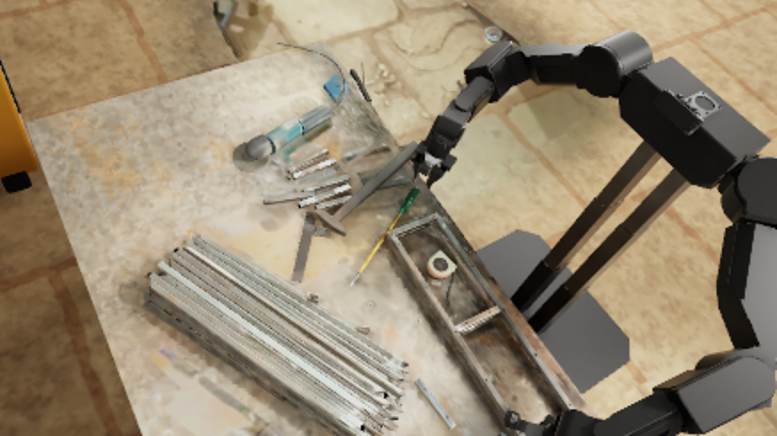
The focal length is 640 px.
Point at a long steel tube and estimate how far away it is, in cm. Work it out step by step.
Location: (315, 356)
Opposite edges: (172, 255), (387, 405)
Span in pixels = √((387 - 172)² + (405 - 255)²) = 262 px
Actual span ≈ 58.9 cm
Depth = focal length · actual span / span in pixels = 640 · 58.9 / 262 = 143.9 cm
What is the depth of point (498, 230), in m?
2.76
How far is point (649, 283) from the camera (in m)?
2.70
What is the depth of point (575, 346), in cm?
222.1
